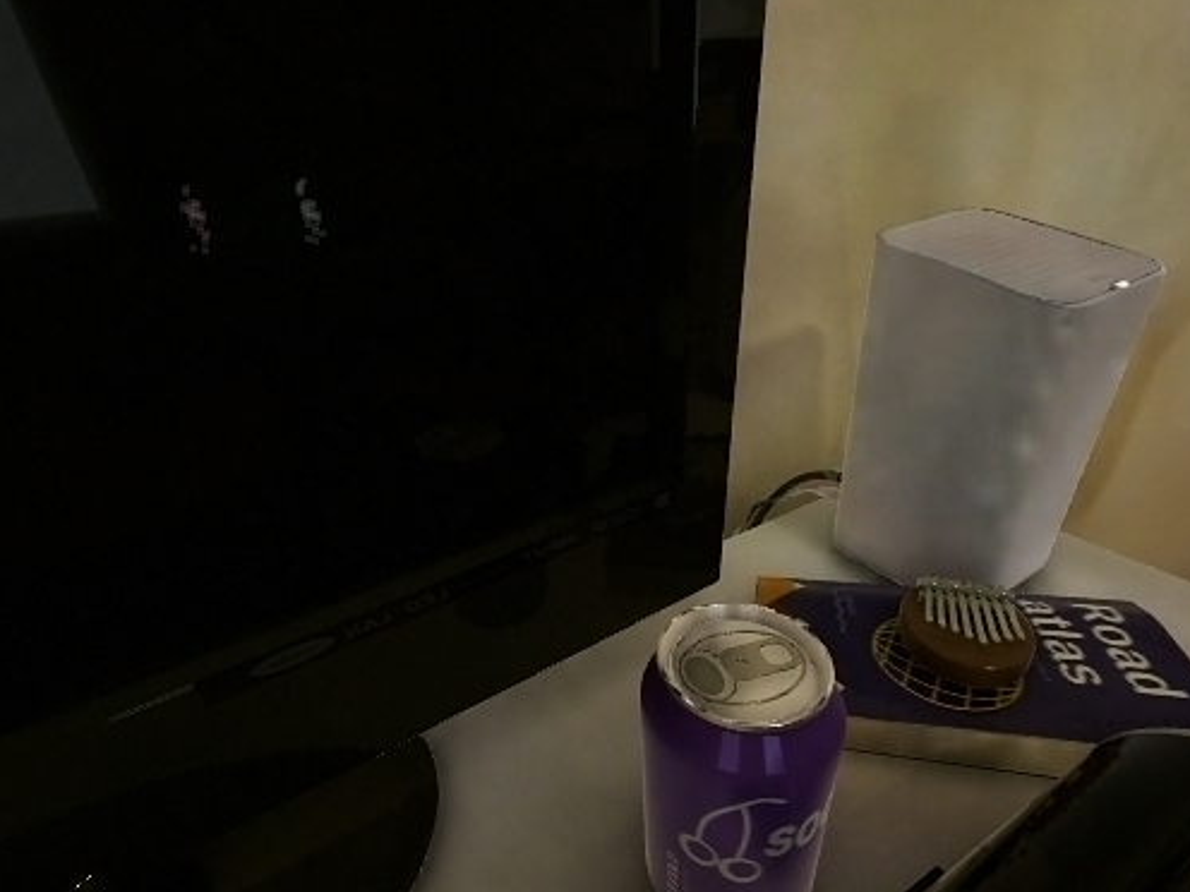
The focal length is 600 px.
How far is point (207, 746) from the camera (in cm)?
22.5
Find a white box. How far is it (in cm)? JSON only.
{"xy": [1016, 387], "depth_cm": 29.1}
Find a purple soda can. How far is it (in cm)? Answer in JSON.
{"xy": [701, 715], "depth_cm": 17.8}
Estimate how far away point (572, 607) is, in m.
0.296
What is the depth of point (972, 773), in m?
0.279
